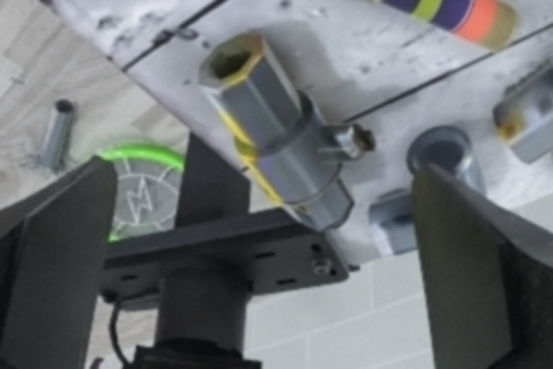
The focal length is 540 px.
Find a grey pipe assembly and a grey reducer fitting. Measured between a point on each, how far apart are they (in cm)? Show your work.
Grey pipe assembly: pixel (230, 83), depth ≈ 20.8 cm
Grey reducer fitting: pixel (544, 109), depth ≈ 21.0 cm
Gap in the image plane ≈ 13.5 cm
Depth gap = 21.0 - 20.8 = 0.2 cm
Straight-line distance = √(gap in the image plane² + depth gap²) = √(13.5² + 0.2²) = 13.5 cm
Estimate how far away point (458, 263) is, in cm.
11.1
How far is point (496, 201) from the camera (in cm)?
31.1
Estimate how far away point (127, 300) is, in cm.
39.2
